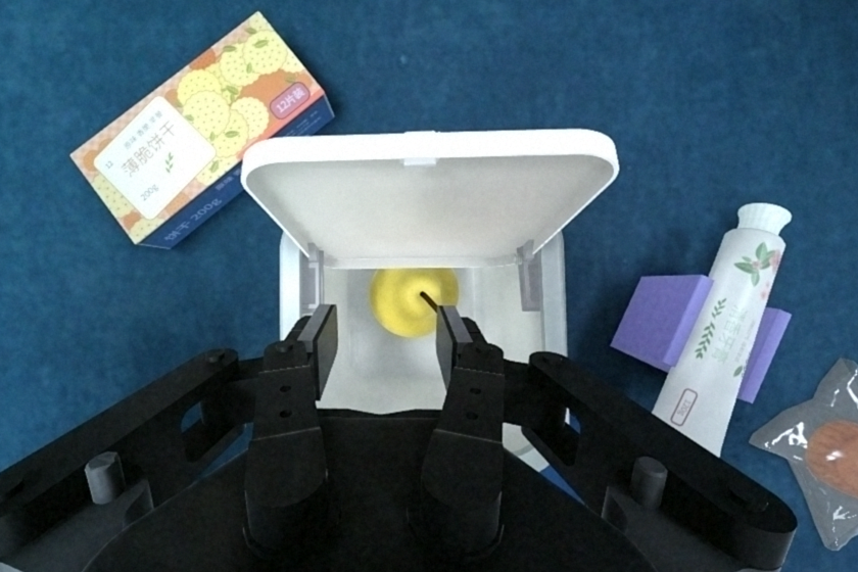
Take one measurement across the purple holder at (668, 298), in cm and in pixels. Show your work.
Real size ≈ 7.8 cm
Opposite edges: (641, 360), (679, 275)
Size in the image = √((679 − 641)² + (360 − 275)²) = 93 px
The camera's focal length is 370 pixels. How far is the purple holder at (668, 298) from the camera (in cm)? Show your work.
Distance from the camera = focal length × real size ÷ size in the image = 370 × 7.8 ÷ 93 = 31.0 cm
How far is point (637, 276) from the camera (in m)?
0.35
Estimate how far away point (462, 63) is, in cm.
35.9
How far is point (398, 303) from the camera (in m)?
0.26
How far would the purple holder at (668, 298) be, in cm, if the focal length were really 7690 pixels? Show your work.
Distance from the camera = focal length × real size ÷ size in the image = 7690 × 7.8 ÷ 93 = 645.0 cm
